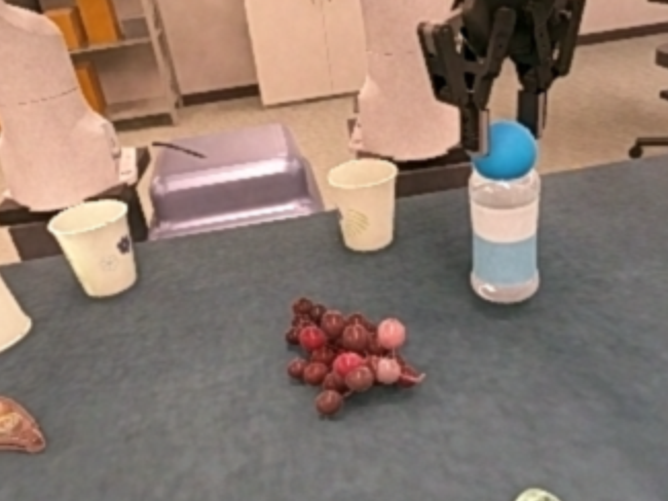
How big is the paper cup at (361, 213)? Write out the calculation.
Physical size: about 10.2 cm
Edges: (361, 160), (361, 249)
Size in pixels = 249 - 160 = 89 px
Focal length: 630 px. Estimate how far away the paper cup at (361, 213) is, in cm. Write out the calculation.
Distance = focal length * physical size / size in pixels = 630 * 10.2 / 89 = 72.2 cm
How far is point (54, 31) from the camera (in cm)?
79.1
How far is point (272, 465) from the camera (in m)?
0.43
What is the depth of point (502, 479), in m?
0.40
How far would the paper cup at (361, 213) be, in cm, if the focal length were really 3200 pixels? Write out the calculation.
Distance = focal length * physical size / size in pixels = 3200 * 10.2 / 89 = 366.7 cm
